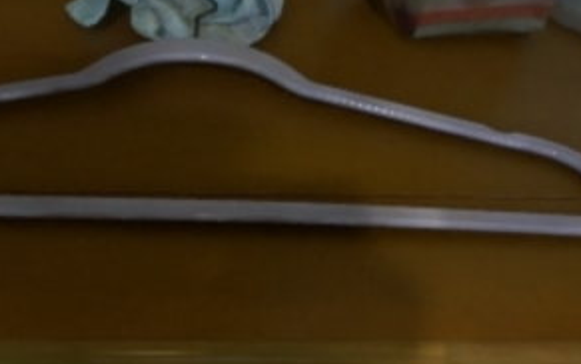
Input: Which has the lower depth value, the light blue cloth at pixel x=248, y=9 or the point at x=578, y=203?
Output: the point at x=578, y=203
Input: Camera distance of the point at x=332, y=77?
Output: 316 mm
Input: What's the range from the camera to the point at x=424, y=143?
Output: 272 mm
Input: For this image, determine the depth of the point at x=488, y=131.
Output: 273 mm
